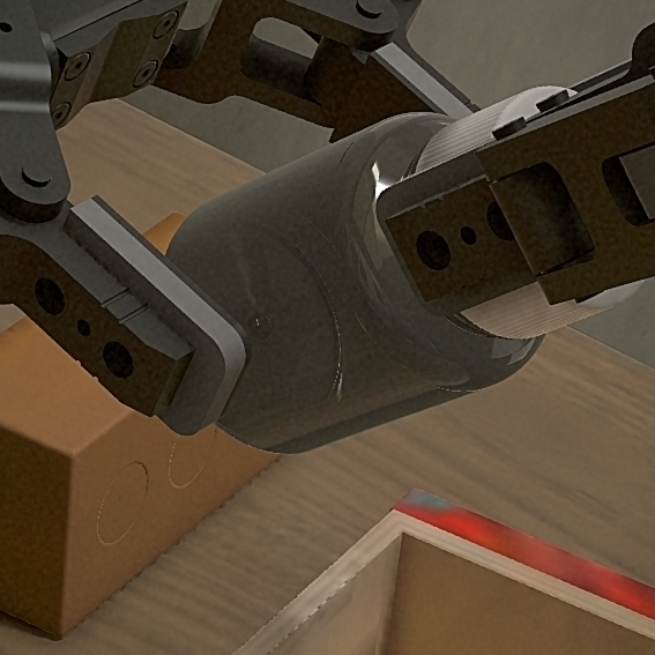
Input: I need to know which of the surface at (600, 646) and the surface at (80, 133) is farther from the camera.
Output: the surface at (80, 133)
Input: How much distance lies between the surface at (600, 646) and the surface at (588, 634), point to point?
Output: approximately 0.003 m
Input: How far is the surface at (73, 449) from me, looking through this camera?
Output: approximately 0.748 m
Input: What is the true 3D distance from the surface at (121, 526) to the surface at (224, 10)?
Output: approximately 0.182 m
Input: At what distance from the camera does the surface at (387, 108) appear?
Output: approximately 0.628 m
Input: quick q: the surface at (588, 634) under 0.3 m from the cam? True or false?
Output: false
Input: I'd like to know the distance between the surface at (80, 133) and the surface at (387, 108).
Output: approximately 0.347 m
